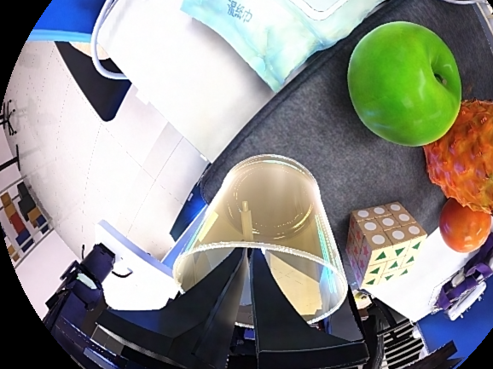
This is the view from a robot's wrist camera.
In the wrist camera image, the vertical offset of the puzzle cube from the gripper's pointing line is 31 mm down.
Measured left/right from the fingertips, the puzzle cube sits 91 mm right.
The remaining forward travel before the fingers are even with the puzzle cube is 9 mm.
